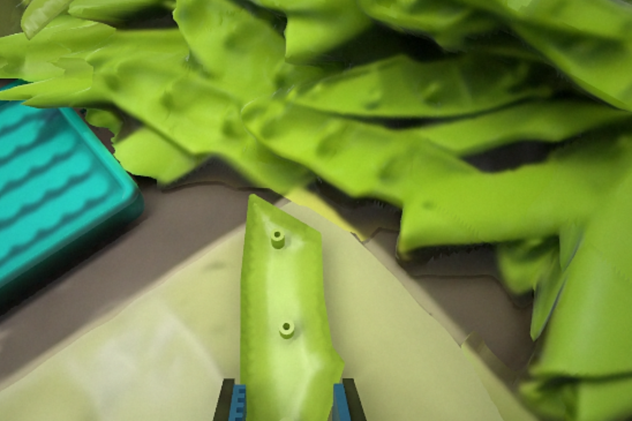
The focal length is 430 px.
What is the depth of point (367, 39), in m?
0.203
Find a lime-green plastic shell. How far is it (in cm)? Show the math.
Location: (294, 362)
Endpoints: (240, 337), (330, 337)
Size in the image = 330 - 240 = 90 px
Real size ≈ 3.2 cm
Distance = focal length · real size / size in the image = 430 · 3.2 / 90 = 15.3 cm
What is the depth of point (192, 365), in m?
0.161
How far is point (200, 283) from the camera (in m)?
0.176
